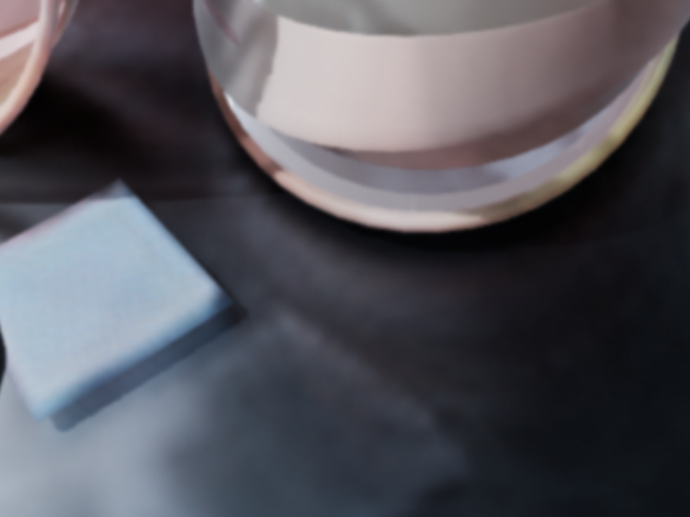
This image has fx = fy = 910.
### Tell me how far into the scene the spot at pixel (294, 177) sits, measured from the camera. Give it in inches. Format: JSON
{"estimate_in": 8}

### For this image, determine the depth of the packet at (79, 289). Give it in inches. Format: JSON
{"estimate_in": 8}

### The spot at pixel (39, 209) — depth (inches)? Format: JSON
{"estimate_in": 8}

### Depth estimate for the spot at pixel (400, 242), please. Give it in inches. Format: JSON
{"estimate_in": 8}

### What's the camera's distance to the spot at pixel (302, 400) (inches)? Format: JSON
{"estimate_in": 7}

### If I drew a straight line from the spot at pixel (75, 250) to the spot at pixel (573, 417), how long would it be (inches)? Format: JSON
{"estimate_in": 4}

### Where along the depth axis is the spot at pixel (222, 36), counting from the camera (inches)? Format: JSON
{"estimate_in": 8}

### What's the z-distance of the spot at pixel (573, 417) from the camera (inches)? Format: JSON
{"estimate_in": 7}

